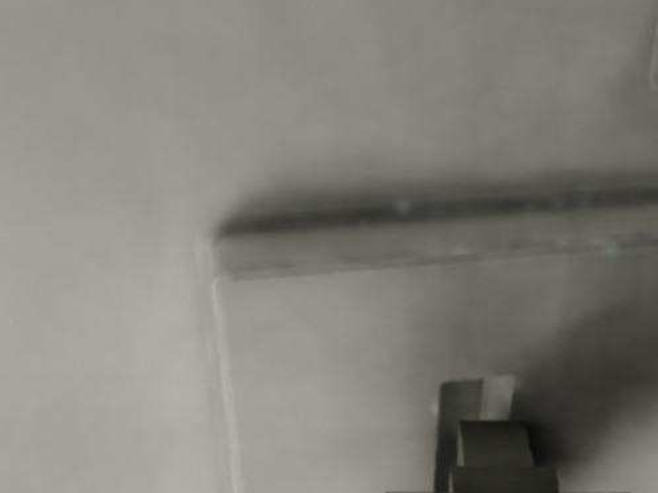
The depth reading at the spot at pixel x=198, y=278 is 96 mm.
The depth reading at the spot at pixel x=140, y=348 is 99 mm.
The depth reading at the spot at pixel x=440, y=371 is 95 mm.
